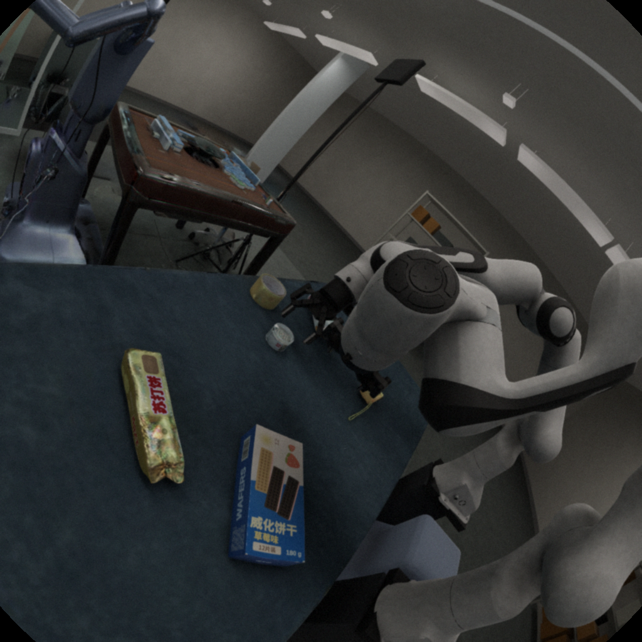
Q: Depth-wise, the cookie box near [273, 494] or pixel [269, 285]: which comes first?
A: cookie box near [273, 494]
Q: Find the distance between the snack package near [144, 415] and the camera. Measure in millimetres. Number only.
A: 323
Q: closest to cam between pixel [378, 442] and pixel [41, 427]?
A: pixel [41, 427]
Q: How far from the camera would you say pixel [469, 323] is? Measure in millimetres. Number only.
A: 280
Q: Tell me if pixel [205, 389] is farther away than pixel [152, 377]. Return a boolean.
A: true
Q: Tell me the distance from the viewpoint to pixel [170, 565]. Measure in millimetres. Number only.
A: 241
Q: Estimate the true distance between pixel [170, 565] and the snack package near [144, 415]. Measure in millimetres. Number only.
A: 200
